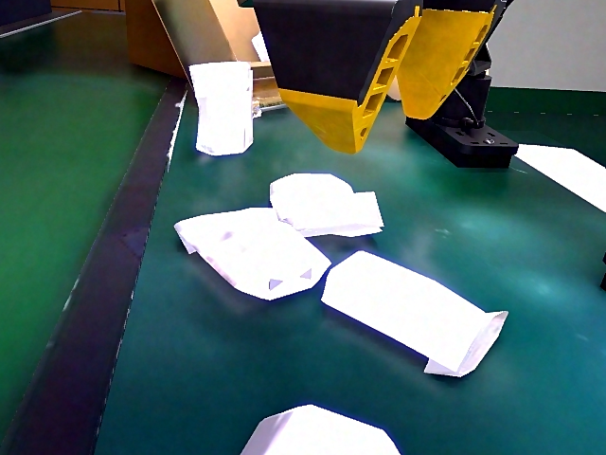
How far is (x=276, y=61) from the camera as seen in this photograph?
0.193 meters

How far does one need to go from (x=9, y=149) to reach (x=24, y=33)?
0.937 m

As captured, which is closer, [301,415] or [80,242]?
[301,415]

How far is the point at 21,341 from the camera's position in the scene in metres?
0.259

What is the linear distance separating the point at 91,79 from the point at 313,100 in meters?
0.766

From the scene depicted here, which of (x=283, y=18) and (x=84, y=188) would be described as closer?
(x=283, y=18)

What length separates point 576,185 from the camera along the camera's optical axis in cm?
142.8

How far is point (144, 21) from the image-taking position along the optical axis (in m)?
0.907

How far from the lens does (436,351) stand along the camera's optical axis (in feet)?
0.839

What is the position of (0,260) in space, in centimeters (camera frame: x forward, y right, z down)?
(32.6, -19.9, 2.2)

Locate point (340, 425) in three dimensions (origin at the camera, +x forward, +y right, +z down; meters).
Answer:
(0.198, 0.015, 0.079)

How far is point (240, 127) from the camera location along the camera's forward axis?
21.20 inches

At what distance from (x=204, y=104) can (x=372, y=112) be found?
347 mm

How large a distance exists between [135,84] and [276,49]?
27.70 inches

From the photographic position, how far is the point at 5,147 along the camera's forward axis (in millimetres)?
515

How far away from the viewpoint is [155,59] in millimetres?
917

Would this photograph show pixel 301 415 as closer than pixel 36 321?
Yes

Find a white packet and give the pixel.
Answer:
(401,298)
